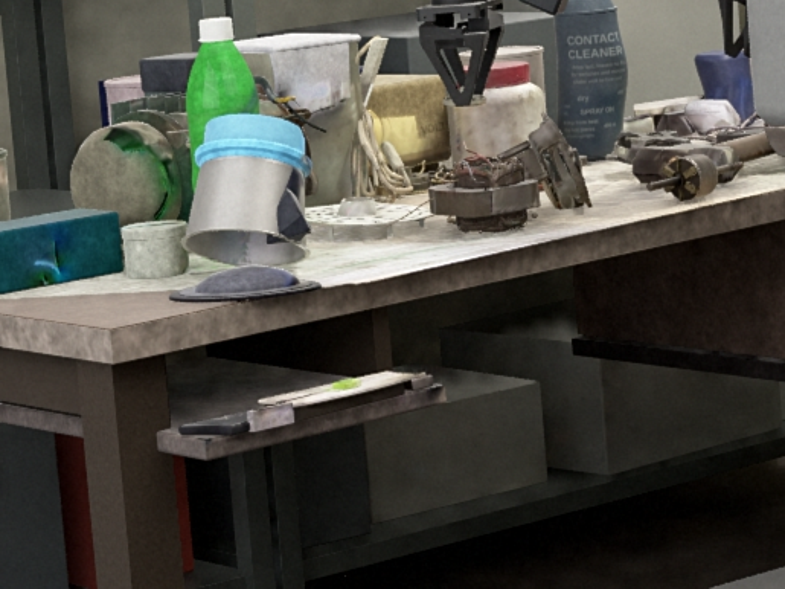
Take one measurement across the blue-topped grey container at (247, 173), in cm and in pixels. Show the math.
Actual size ≈ 9.8 cm
Edges: (195, 189), (304, 191)
Apparent size = √((304 − 195)² + (191 − 189)²) = 109 px
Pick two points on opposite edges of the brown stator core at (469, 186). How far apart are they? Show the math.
Actual size ≈ 7.6 cm
Edges: (464, 231), (474, 152)
Apparent size = √((474 − 464)² + (231 − 152)²) = 80 px
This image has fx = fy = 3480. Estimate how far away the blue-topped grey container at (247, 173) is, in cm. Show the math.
Depth = focal length × actual size ÷ apparent size = 3480 × 9.8 ÷ 109 = 312.9 cm
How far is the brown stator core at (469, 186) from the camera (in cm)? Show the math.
Depth = focal length × actual size ÷ apparent size = 3480 × 7.6 ÷ 80 = 330.6 cm
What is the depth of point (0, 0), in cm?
416.7
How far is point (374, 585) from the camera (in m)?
4.287
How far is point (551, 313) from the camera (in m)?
4.529
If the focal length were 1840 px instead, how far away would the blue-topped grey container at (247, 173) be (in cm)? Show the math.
Depth = focal length × actual size ÷ apparent size = 1840 × 9.8 ÷ 109 = 165.4 cm
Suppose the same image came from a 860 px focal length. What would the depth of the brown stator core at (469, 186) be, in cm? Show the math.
Depth = focal length × actual size ÷ apparent size = 860 × 7.6 ÷ 80 = 81.7 cm
